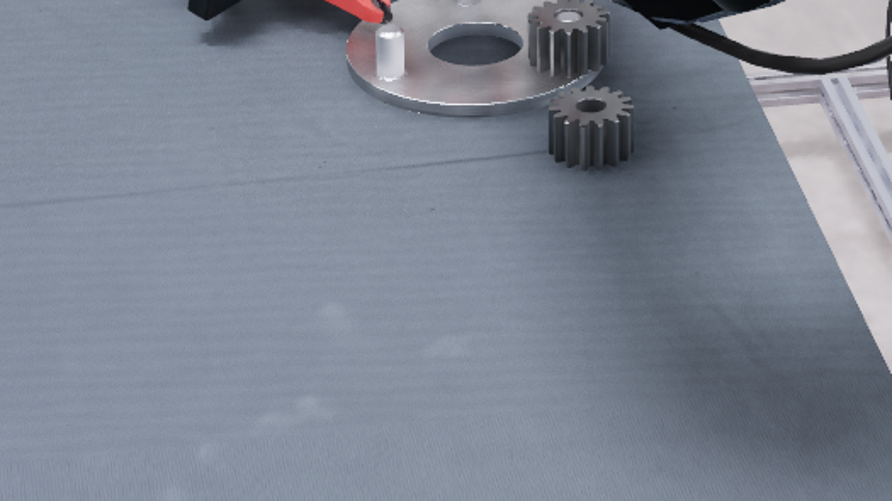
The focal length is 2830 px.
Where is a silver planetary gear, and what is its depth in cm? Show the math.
Location: (593, 138)
Opposite edges: (548, 128), (633, 128)
Apparent span = 633 - 548 = 85 px
Physical span ≈ 4.2 cm
Distance from the camera = focal length * physical span / apparent span = 2830 * 4.2 / 85 = 139.8 cm
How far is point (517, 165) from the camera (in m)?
1.40
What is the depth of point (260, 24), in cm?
155.1
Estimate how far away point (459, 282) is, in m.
1.31
